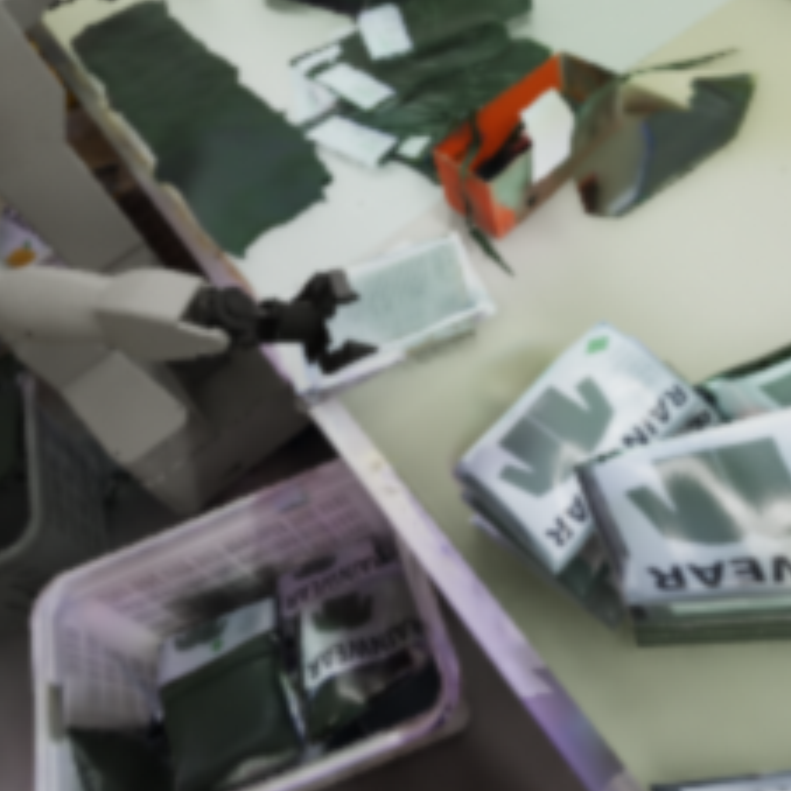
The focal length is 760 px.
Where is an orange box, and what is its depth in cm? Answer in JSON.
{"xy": [554, 152], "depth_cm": 115.7}
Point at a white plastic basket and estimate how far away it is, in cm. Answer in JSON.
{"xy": [124, 600], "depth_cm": 171.2}
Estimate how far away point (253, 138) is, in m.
1.547
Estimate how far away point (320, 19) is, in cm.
173.5
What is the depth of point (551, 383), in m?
0.924
